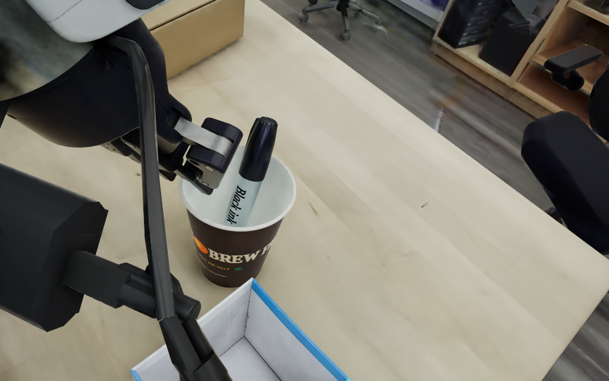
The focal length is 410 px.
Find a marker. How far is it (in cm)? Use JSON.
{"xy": [236, 203], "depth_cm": 34.1}
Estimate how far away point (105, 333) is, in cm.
32.5
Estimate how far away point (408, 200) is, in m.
0.487
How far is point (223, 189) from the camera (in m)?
0.367
